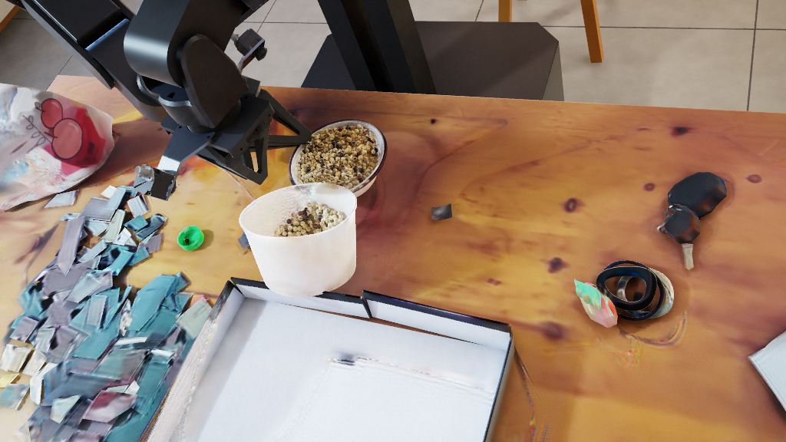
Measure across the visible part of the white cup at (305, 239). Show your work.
Real span ≈ 10.7 cm
Opposite edges: (248, 239), (355, 239)
Apparent span = 355 - 248 = 107 px
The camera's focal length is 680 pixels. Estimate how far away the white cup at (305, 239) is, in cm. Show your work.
Distance = focal length · real span / apparent span = 680 · 10.7 / 107 = 68.0 cm
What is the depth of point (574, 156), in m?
0.749
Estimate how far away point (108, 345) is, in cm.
76.2
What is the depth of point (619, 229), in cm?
68.5
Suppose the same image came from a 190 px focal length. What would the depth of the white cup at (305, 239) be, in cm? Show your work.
Distance = focal length · real span / apparent span = 190 · 10.7 / 107 = 19.0 cm
